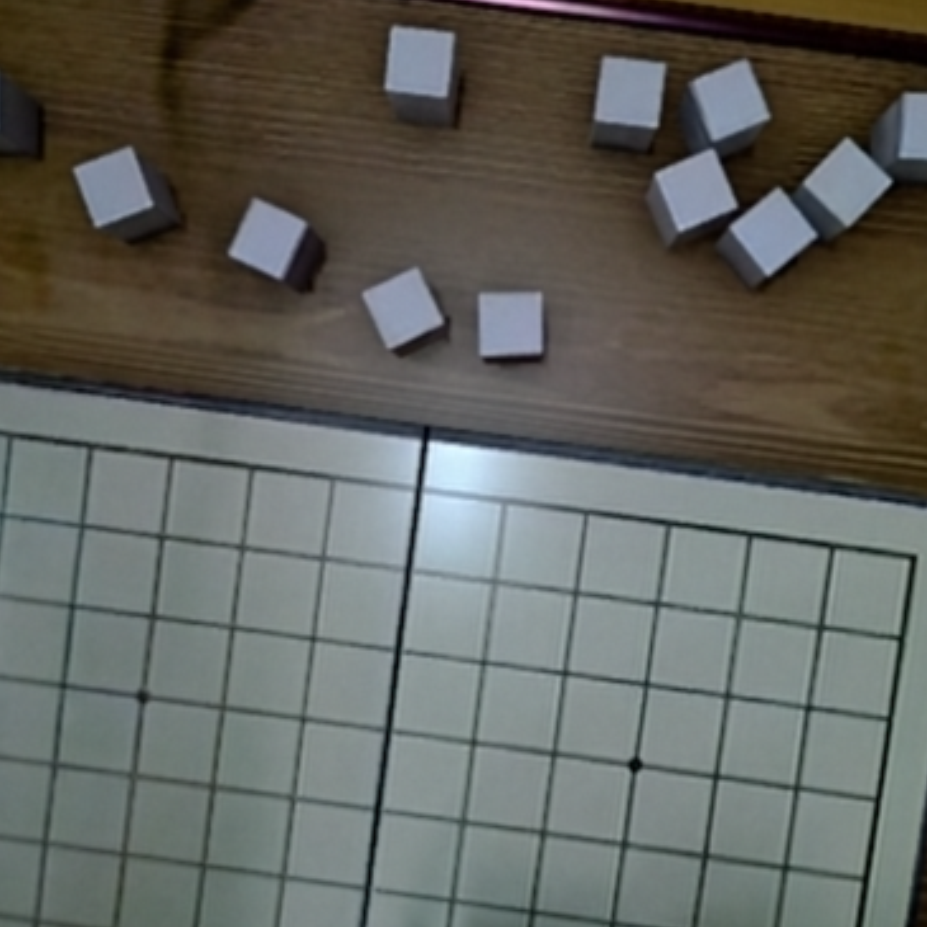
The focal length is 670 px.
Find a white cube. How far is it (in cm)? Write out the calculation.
Location: (504, 326)
Opposite edges: (510, 292), (510, 363)
Size in the image = 363 - 292 = 71 px
True size ~ 1.2 cm
Depth = focal length * true size / size in the image = 670 * 1.2 / 71 = 11.3 cm
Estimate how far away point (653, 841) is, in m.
0.115
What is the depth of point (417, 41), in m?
0.116
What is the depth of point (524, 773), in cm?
11.5
